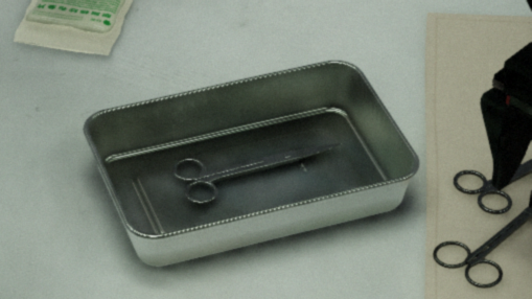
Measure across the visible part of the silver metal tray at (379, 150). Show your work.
Real span ≈ 23.5 cm
Edges: (109, 193), (395, 124)
Span in pixels = √((395 - 109)² + (193 - 124)²) = 294 px
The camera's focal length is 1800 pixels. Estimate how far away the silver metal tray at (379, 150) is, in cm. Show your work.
Depth = focal length × real span / span in pixels = 1800 × 23.5 / 294 = 143.9 cm
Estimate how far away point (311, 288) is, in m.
1.35
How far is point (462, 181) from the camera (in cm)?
143.6
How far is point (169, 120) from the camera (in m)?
1.46
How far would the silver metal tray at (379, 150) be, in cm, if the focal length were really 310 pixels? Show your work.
Depth = focal length × real span / span in pixels = 310 × 23.5 / 294 = 24.8 cm
